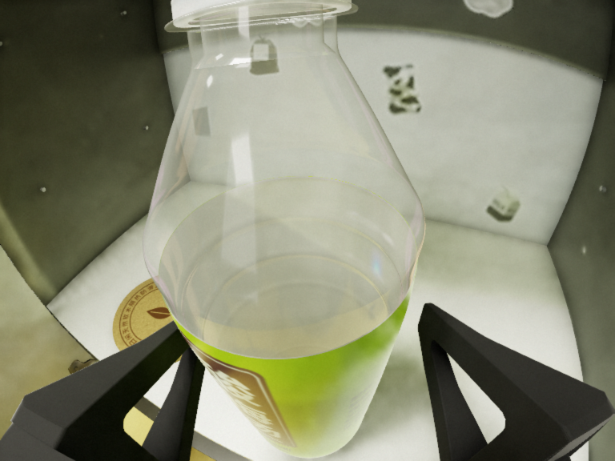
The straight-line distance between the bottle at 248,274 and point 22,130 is 12 inches.
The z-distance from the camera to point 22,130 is 7 inches.
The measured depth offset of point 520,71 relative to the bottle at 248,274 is 6 inches.
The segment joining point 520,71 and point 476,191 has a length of 5 inches.
